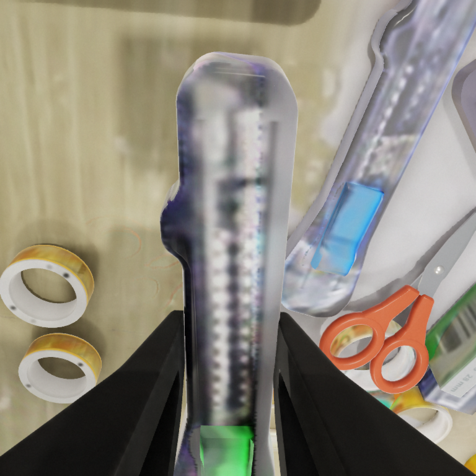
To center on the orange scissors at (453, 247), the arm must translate right.
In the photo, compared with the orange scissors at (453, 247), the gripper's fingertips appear lower.
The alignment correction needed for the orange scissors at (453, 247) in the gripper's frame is 0.088 metres right and 0.016 metres down.
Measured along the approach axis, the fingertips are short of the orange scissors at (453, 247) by 0.064 metres.
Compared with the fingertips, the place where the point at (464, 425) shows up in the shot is lower.
